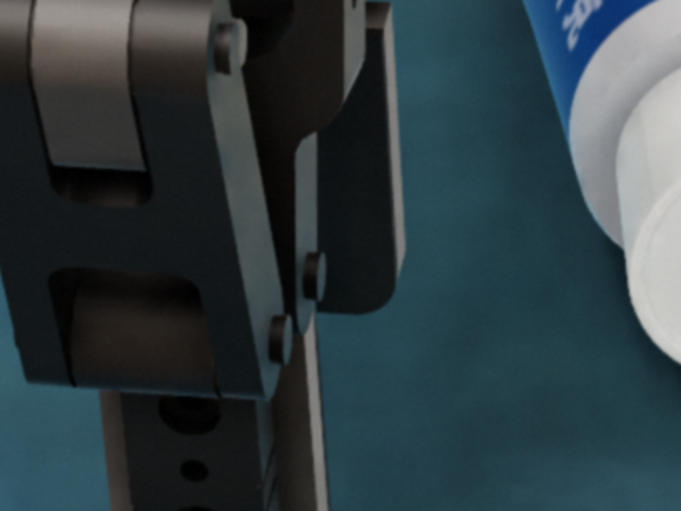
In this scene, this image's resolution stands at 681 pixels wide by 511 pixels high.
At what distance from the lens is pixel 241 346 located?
0.731 metres

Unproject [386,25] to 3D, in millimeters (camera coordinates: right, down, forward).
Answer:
(5, -25, 804)

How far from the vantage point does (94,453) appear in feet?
2.795

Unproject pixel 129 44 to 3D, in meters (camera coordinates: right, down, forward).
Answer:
(-0.020, -0.020, 0.698)

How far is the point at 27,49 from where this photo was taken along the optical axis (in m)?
0.699

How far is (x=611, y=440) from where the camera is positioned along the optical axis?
0.849 meters

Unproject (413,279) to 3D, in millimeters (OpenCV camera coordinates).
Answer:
(8, 3, 874)

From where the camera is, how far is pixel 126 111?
701 mm

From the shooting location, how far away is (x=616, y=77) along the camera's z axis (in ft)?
2.769

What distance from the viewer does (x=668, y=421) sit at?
852 mm

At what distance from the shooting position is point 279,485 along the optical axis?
0.777m

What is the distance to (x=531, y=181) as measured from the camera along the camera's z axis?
0.888m
